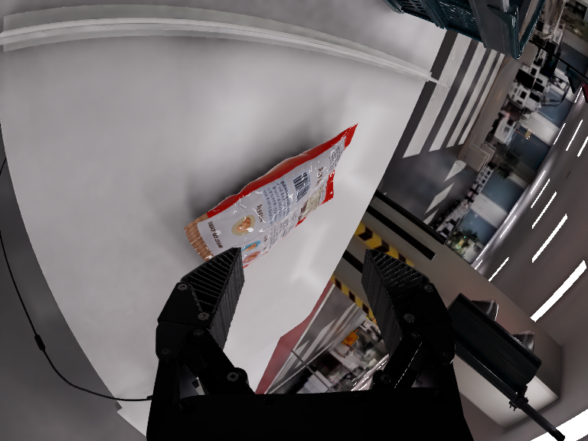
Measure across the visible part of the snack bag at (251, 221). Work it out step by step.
Physical span: about 17.8 cm
Edge pixels: (201, 256), (338, 162)
Span in pixels = sqrt((338 - 201)^2 + (256 - 162)^2) = 166 px
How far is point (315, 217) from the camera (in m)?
0.500
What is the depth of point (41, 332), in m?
1.005
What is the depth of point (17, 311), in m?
0.854
